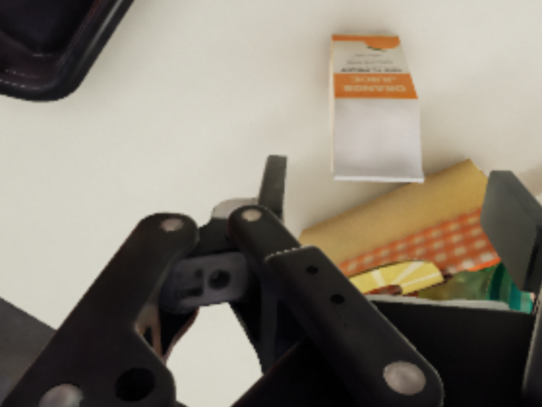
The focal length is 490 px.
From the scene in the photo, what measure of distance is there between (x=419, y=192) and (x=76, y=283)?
0.998 feet

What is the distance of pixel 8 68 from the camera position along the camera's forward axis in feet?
0.922

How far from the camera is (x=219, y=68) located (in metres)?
0.291

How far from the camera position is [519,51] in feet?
0.867

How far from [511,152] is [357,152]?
162 millimetres

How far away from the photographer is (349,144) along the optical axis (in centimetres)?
21.0

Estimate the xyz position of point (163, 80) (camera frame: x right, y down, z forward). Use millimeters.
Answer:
(-65, -77, 300)

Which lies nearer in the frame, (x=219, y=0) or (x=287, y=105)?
(x=219, y=0)

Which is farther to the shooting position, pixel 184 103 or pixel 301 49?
pixel 184 103

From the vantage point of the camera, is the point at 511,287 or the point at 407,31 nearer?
the point at 407,31

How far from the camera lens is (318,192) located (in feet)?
1.159

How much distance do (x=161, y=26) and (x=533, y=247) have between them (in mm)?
228

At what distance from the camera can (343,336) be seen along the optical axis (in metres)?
0.082

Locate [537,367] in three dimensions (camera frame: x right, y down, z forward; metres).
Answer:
(0.041, 0.025, 0.077)

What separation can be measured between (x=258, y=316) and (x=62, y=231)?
323 mm

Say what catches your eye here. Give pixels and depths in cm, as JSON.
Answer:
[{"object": "orange juice carton", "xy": [368, 62], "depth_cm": 23.9}]

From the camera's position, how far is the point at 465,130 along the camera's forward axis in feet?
1.002

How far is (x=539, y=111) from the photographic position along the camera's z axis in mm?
290
